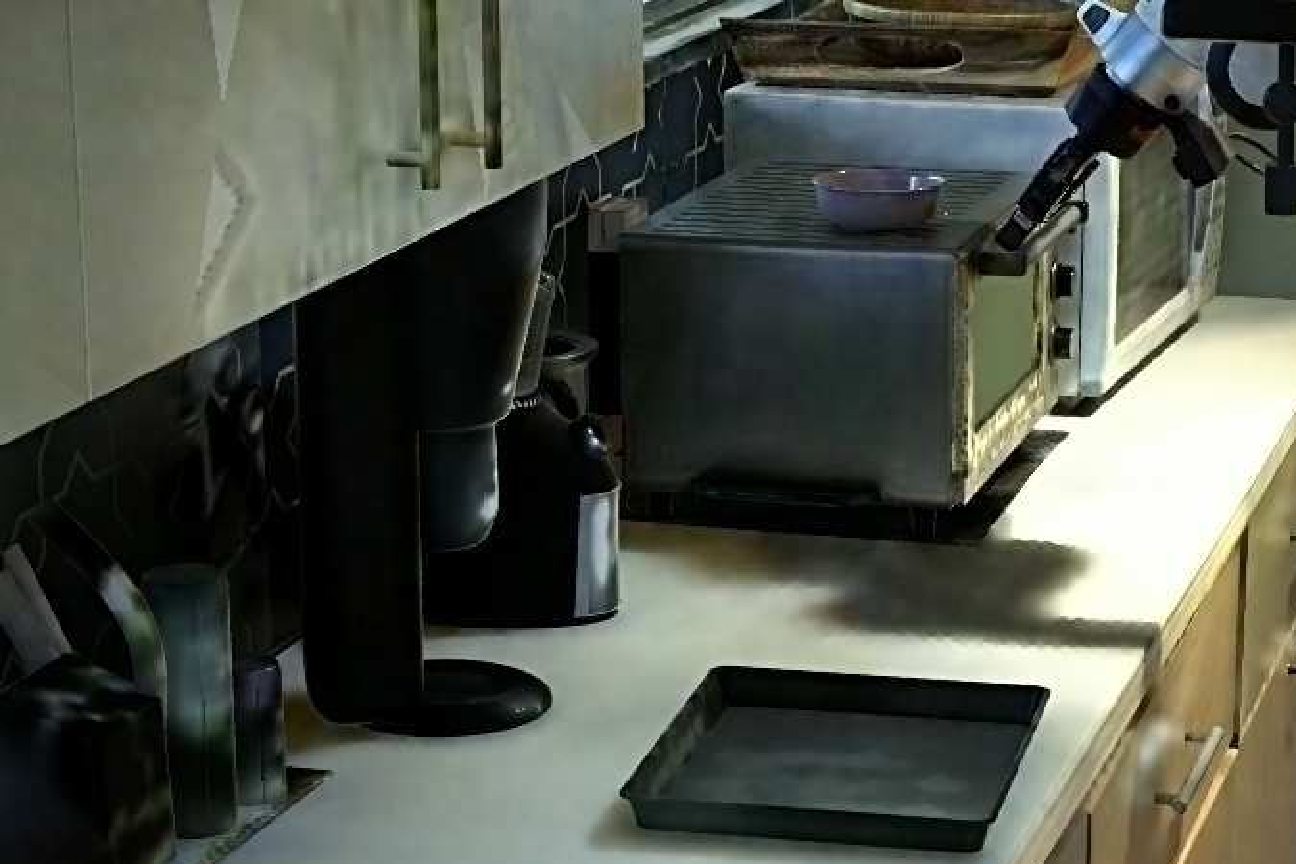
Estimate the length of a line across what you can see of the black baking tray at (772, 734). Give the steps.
Physical span ~ 25.3 cm
Edge pixels: (654, 744), (1017, 770)
Apparent span = sqrt((1017 - 654)**2 + (770 - 744)**2) = 364 px
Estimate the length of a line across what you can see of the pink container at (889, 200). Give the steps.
Physical span ~ 10.4 cm
Edge pixels: (817, 200), (938, 200)
Apparent span = 938 - 817 = 121 px
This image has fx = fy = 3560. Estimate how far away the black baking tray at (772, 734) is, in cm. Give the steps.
Distance from the camera = focal length * physical span / apparent span = 3560 * 25.3 / 364 = 247.4 cm
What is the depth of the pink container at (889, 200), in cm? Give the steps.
Distance from the camera = focal length * physical span / apparent span = 3560 * 10.4 / 121 = 306.0 cm
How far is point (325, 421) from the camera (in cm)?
249.3
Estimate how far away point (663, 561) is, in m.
3.004
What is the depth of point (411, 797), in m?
2.434
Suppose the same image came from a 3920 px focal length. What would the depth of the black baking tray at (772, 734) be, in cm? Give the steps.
Distance from the camera = focal length * physical span / apparent span = 3920 * 25.3 / 364 = 272.5 cm
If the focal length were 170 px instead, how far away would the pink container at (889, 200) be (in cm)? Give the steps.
Distance from the camera = focal length * physical span / apparent span = 170 * 10.4 / 121 = 14.6 cm
